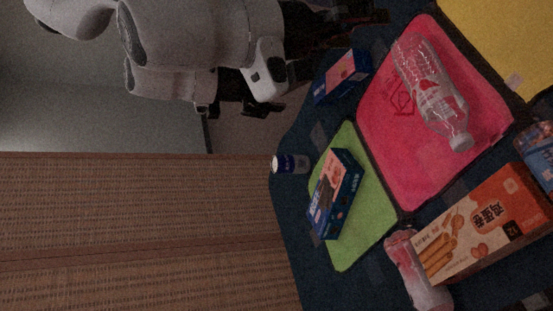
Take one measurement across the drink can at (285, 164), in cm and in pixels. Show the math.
Physical span: about 11.3 cm
Edges: (270, 164), (310, 164)
Span in pixels = 310 - 270 = 40 px
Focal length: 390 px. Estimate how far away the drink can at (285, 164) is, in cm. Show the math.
Distance = focal length * physical span / span in pixels = 390 * 11.3 / 40 = 110.2 cm
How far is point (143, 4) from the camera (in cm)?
39.8
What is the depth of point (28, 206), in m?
1.383
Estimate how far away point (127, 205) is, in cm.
150.5
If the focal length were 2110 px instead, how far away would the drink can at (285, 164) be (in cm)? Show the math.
Distance = focal length * physical span / span in pixels = 2110 * 11.3 / 40 = 596.1 cm
